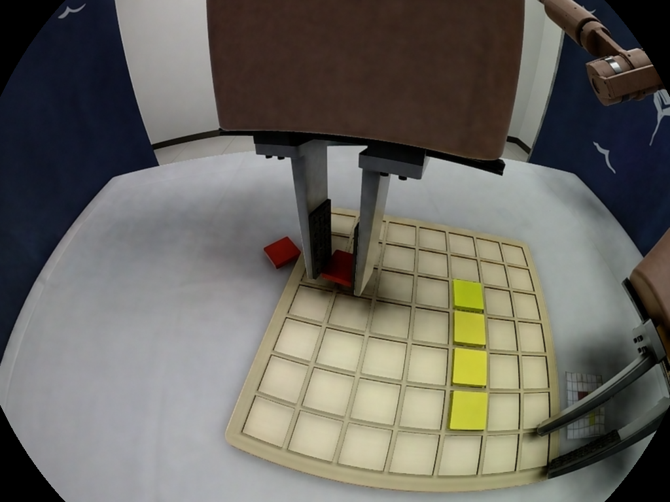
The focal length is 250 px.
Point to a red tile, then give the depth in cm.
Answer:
(274, 253), 21.5 cm

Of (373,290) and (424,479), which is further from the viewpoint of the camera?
(373,290)

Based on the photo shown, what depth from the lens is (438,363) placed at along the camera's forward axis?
0.15 m

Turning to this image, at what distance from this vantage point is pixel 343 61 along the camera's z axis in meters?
0.07

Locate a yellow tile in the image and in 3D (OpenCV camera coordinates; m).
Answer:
(466,407), at (0.080, 0.096, 0.120)

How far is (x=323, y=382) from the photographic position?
14.3 centimetres

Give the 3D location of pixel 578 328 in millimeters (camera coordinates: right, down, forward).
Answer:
(228, 73, 153)

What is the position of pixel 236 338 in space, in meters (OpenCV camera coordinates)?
(-0.071, 0.063, 0.168)

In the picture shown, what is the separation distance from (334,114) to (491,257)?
19.9cm

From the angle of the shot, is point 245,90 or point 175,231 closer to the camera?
point 245,90

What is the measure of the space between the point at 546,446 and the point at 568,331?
11.0 cm

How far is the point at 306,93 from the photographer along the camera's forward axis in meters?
0.09

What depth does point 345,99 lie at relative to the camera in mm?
82

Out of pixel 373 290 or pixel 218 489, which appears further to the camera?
pixel 373 290

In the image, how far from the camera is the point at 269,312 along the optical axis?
183 mm

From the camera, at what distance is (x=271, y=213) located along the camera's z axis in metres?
0.26

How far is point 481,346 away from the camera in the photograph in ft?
0.49

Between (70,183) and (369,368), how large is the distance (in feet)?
1.78

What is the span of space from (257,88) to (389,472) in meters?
0.20
